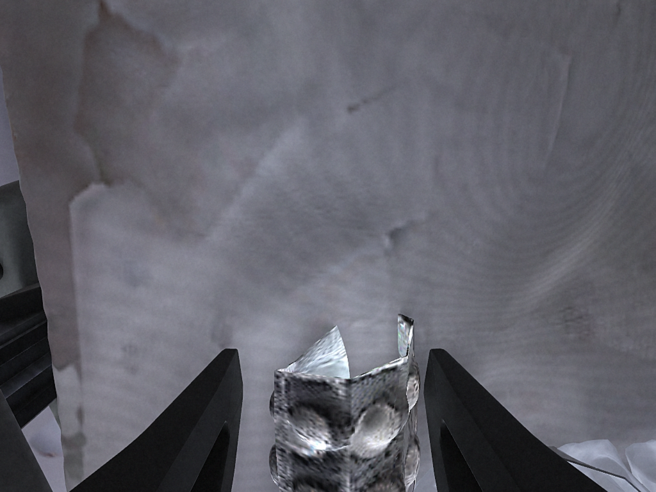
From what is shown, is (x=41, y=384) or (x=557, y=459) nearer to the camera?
(x=557, y=459)

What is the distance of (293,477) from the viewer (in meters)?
0.094

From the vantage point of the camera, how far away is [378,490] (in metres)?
0.090

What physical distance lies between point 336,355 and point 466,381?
0.039 meters

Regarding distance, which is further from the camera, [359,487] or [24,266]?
[24,266]

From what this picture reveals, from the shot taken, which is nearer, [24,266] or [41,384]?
[41,384]

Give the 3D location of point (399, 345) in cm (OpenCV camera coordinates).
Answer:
(1.8, 2.5, 11.1)

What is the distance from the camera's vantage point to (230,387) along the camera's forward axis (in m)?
0.089

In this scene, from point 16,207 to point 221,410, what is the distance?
2.405 ft

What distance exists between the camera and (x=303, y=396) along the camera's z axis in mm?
89

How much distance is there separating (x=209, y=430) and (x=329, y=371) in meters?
0.042

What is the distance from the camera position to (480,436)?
0.067 metres

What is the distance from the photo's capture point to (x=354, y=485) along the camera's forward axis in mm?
88

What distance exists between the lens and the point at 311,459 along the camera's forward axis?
0.091 metres

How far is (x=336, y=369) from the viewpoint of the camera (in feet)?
0.367

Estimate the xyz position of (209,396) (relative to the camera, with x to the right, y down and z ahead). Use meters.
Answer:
(-0.020, 0.026, 0.076)

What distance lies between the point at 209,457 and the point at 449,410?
1.85 inches
